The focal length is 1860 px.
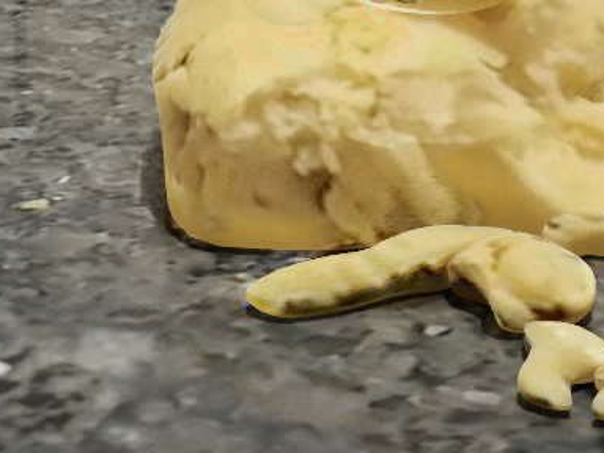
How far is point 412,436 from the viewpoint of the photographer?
37.8 cm

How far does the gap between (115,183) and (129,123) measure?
4.3cm

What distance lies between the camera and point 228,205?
450mm

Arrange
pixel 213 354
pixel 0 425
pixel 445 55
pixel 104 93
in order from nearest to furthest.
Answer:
pixel 0 425, pixel 213 354, pixel 445 55, pixel 104 93

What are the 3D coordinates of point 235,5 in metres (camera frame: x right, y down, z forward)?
(-0.016, -0.054, 0.455)

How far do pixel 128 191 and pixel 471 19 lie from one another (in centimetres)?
10.5

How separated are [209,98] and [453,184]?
0.206 ft

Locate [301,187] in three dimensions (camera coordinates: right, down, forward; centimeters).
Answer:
(0.0, -0.9, 44.7)

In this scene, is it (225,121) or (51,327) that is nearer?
(51,327)

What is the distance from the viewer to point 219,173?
0.449 meters

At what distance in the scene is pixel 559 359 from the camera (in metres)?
0.393

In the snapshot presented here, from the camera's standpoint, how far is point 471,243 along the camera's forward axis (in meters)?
0.438

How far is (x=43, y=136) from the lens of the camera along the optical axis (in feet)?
1.718

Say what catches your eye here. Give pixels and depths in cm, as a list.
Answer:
- dough trimming (546, 291): 41.6 cm

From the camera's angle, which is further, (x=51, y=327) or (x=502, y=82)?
(x=502, y=82)

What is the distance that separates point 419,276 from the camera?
43.2 cm

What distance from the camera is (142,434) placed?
37.8cm
